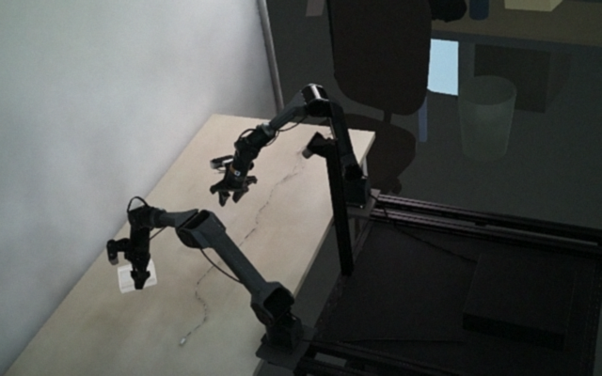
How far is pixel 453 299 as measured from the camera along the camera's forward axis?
2.021 m

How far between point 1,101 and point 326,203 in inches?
41.52

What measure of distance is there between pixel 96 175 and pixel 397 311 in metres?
1.034

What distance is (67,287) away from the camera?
2221mm

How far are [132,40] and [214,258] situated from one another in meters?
0.768

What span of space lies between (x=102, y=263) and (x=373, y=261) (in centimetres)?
87.6

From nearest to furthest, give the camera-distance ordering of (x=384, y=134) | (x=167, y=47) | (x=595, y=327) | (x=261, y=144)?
1. (x=595, y=327)
2. (x=261, y=144)
3. (x=167, y=47)
4. (x=384, y=134)

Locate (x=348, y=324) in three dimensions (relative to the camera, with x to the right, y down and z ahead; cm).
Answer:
(13.3, 38.2, 200.1)

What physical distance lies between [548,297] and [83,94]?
4.782 feet

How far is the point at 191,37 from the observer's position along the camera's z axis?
2691 mm

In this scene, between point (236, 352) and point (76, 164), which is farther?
point (76, 164)

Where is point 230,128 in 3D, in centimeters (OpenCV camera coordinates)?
(-27.6, -23.5, 282.4)

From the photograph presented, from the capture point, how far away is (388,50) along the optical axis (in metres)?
2.955

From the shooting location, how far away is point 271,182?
2.524 metres

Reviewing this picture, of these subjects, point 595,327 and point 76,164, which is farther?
point 76,164

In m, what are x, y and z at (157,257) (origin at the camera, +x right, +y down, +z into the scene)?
(-0.461, 0.222, 2.306)

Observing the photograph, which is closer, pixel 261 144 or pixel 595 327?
pixel 595 327

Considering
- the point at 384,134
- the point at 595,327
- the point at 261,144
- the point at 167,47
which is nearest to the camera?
the point at 595,327

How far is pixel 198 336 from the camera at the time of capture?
6.663ft

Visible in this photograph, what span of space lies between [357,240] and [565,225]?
62.8 cm

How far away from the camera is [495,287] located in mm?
1945

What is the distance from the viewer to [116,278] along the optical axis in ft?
7.395

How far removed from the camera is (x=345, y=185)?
2.285 m
